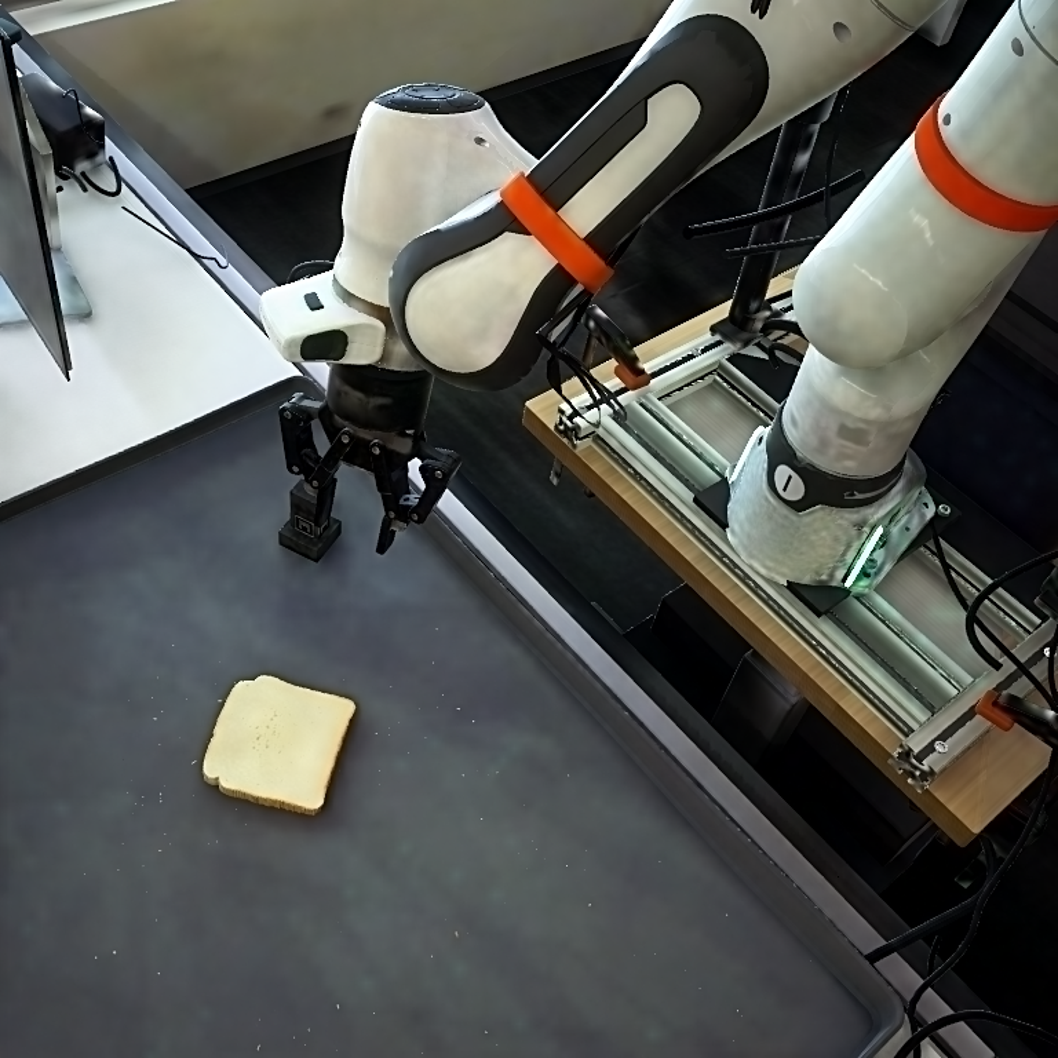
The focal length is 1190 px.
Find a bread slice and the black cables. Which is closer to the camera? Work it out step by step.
Bread slice: pixel (256, 732), depth ≈ 95.5 cm
Black cables: pixel (912, 1042), depth ≈ 86.6 cm
Comparison: 86.6 < 95.5
Answer: black cables
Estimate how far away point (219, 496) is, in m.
1.119
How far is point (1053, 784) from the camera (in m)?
1.053
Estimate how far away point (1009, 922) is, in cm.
176.5
